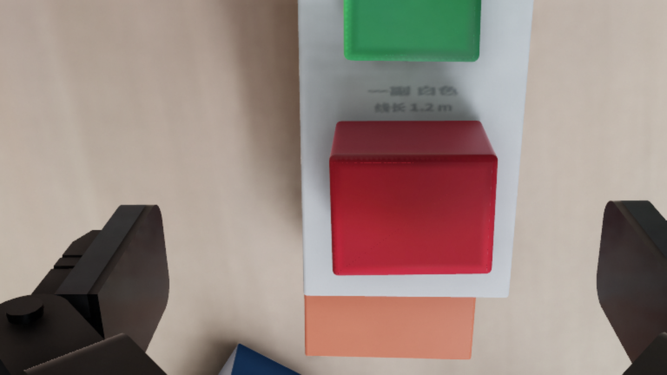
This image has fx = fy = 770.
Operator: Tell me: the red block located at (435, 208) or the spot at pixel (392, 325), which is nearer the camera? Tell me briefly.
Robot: The nearer one is the red block located at (435, 208).
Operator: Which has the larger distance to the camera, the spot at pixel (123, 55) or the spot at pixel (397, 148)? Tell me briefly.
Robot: The spot at pixel (123, 55), it's more distant.
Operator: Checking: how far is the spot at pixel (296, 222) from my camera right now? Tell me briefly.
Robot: Depth: 34.3 centimeters.
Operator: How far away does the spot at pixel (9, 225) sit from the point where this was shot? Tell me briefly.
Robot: 34.6 centimeters.
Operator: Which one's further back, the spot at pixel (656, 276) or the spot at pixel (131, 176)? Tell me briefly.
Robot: The spot at pixel (131, 176) is farther.
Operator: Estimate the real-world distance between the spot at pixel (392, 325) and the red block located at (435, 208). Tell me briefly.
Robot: Best guess: 9.4 centimeters.
